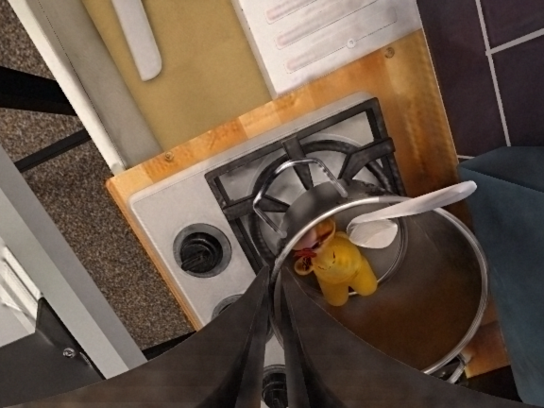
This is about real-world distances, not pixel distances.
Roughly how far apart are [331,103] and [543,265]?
14.9cm

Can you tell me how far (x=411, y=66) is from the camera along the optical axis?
0.613ft

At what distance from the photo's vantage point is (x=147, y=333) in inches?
34.96

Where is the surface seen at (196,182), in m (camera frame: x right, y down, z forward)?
(-0.059, -0.017, 0.200)

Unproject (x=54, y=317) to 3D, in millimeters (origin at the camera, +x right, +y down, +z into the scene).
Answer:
(-169, 89, 198)

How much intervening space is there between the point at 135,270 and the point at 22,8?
77.5 cm

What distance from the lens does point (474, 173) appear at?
13.9 cm

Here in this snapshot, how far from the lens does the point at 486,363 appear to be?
25.3cm

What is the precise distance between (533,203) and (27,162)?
0.842 m

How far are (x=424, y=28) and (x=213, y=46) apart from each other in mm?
203

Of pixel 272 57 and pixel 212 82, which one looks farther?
pixel 212 82

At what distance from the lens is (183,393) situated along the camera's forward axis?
0.096 ft

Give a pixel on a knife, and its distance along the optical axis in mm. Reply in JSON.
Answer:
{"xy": [144, 55], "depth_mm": 275}

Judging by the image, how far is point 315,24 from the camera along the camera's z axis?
181 mm

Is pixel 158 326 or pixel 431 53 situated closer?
pixel 431 53

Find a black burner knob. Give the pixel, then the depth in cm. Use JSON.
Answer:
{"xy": [207, 251], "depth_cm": 19.7}

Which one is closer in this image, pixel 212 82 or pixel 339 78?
pixel 339 78

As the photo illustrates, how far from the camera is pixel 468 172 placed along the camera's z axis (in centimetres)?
14.5

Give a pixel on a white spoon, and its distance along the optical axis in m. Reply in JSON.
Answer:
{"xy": [363, 230], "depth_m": 0.157}

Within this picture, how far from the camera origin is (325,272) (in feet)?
0.464
